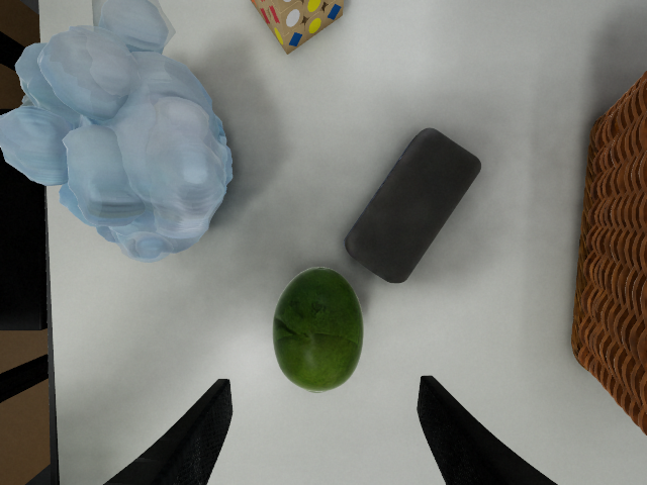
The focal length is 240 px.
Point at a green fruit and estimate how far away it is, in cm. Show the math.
Location: (318, 346)
Endpoints: (317, 266), (317, 393)
Size in pixels = 393 − 266 = 127 px
Real size ≈ 7.8 cm
Distance = focal length × real size / size in pixels = 240 × 7.8 / 127 = 14.7 cm
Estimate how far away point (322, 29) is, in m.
0.20
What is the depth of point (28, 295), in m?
0.41
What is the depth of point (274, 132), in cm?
20.0
